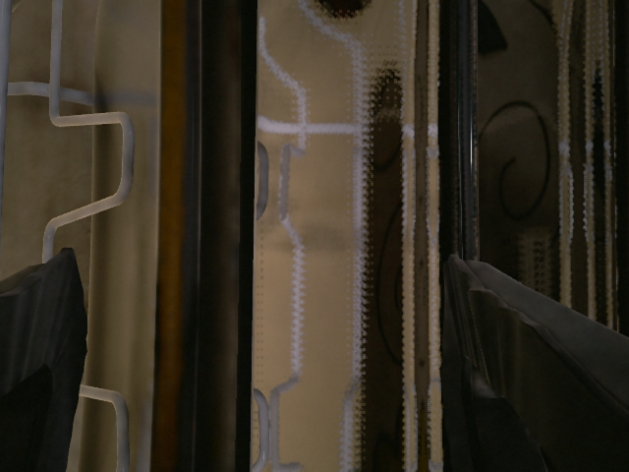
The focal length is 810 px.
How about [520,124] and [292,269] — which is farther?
[292,269]

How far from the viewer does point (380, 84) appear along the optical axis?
0.592 feet

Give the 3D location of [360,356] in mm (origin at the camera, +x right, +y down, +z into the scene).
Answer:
(10, 27, 183)

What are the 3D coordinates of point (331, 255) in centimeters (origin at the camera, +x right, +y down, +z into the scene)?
(0.4, 0.5, 20.6)

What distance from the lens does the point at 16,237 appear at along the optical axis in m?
0.295

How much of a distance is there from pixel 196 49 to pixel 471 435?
0.055 m

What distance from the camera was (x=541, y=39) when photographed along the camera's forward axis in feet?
0.671

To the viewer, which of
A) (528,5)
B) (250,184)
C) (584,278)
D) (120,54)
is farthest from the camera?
(120,54)

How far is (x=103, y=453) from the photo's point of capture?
10.37 inches

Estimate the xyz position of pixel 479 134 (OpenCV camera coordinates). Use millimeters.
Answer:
(47, -29, 233)

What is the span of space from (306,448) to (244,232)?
10.5cm

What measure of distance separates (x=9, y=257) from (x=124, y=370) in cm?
7.5

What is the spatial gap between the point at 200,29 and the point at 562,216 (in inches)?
4.68

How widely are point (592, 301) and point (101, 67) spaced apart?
0.190 metres

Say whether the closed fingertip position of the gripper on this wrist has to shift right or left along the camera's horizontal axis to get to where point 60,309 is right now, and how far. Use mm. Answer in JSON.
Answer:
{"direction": "left", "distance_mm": 25}

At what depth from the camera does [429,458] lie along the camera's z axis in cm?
13.4

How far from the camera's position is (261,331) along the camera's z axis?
0.890ft

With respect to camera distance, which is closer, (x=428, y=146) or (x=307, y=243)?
(x=428, y=146)

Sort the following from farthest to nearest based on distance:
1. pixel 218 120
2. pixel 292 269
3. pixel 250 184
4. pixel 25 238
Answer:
pixel 25 238 → pixel 292 269 → pixel 250 184 → pixel 218 120

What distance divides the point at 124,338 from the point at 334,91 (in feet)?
0.346

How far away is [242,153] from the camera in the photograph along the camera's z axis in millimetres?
132

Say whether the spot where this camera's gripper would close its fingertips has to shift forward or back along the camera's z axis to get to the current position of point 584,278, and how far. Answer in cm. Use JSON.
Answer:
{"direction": "forward", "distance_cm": 7.1}

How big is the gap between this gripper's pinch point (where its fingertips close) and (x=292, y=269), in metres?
0.136

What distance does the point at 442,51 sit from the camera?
0.408 feet

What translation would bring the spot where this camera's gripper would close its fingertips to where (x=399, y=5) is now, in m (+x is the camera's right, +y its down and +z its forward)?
(0.024, -0.058, 0.067)

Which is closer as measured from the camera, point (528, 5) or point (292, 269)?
point (528, 5)

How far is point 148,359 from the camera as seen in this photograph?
0.675 feet
